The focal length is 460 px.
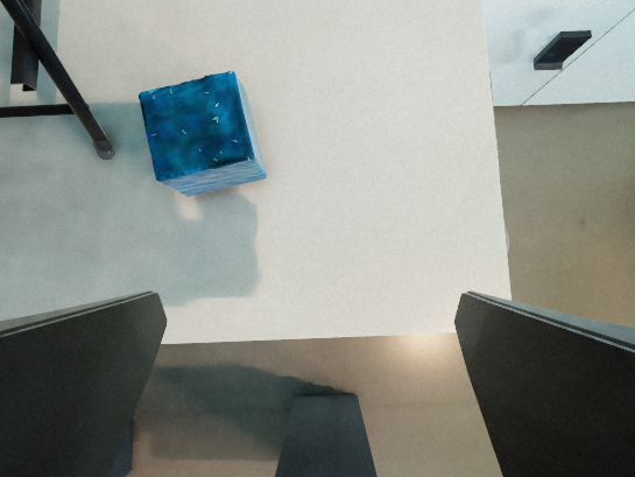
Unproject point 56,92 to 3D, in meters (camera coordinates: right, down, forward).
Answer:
(-0.190, -0.107, 0.329)

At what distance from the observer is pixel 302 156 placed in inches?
12.66

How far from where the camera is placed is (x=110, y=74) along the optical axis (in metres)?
0.329

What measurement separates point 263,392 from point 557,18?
92.8cm

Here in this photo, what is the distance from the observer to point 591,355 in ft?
0.195

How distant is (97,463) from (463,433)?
1.094 m

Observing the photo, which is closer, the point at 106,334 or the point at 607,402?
the point at 607,402

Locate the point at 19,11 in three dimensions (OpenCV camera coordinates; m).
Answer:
(-0.150, -0.115, 0.224)

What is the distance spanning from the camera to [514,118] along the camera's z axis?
1.088 meters

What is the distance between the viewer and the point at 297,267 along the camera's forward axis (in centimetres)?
31.7

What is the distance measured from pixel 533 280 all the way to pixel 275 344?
2.017ft

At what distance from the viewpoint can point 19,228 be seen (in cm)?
32.2

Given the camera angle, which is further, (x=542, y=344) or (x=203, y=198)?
(x=203, y=198)

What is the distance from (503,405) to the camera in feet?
0.289

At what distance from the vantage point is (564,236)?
42.00 inches

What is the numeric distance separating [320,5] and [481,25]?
12.1cm

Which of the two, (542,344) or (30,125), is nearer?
(542,344)
